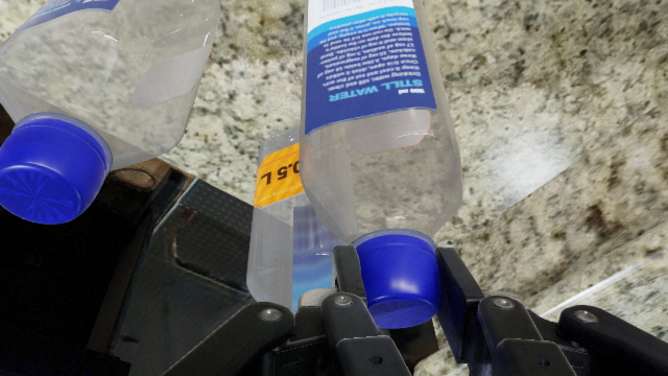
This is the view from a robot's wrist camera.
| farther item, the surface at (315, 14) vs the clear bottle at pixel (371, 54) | The surface at (315, 14) |
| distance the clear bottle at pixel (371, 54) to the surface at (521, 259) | 27 cm |
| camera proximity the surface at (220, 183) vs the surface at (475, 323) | The surface at (475, 323) |
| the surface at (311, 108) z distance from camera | 18 cm |
